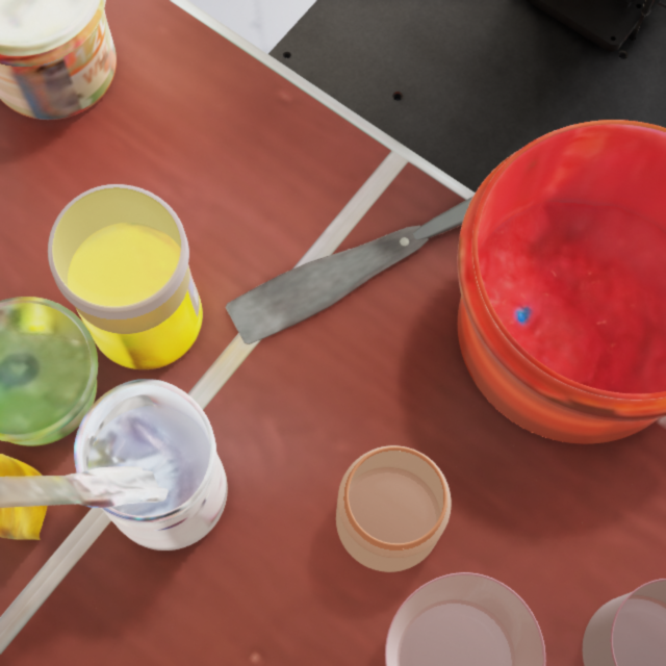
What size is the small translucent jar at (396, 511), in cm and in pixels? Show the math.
Actual size ≈ 8.5 cm
Edges: (340, 483), (442, 534)
Size in the image = √((442 - 340)² + (534 - 483)²) = 114 px
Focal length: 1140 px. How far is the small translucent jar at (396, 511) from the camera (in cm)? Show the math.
Depth = focal length · actual size / size in the image = 1140 · 8.5 / 114 = 85.0 cm
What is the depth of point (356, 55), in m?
1.408
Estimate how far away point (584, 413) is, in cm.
81.8
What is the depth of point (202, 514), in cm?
86.6
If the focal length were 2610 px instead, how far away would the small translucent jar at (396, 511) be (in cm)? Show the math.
Depth = focal length · actual size / size in the image = 2610 · 8.5 / 114 = 194.6 cm
